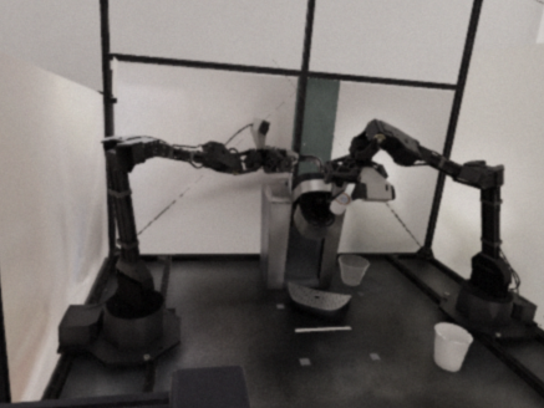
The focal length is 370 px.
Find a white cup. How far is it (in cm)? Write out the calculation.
Position in the image: (454, 335)
Opposite edges: (439, 365), (457, 326)
Size in the image = √((457 − 439)² + (365 − 326)²) = 43 px
Physical size ≈ 10.0 cm
Distance from the camera = focal length × physical size ÷ size in the image = 370 × 10.0 ÷ 43 = 86.0 cm
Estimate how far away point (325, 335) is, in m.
0.914
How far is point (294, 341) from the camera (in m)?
0.881
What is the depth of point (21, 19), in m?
1.932
